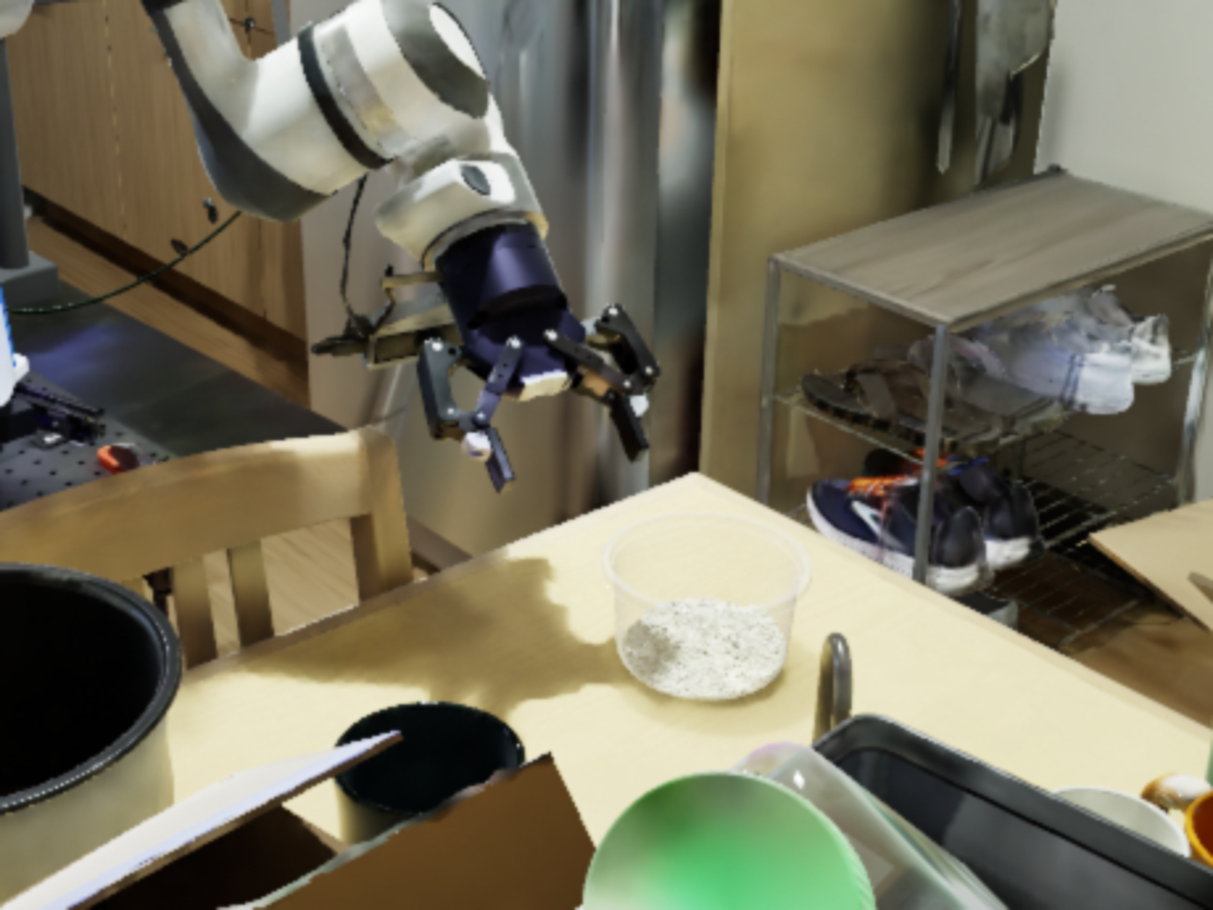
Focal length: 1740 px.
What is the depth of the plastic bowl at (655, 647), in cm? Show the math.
Actual size ≈ 11.8 cm
Opposite edges: (615, 605), (795, 605)
Size in pixels = 795 - 615 = 180 px
Depth = focal length * actual size / size in pixels = 1740 * 11.8 / 180 = 114.1 cm
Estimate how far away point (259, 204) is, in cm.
110.8
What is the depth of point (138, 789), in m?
0.880
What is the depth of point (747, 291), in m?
2.371
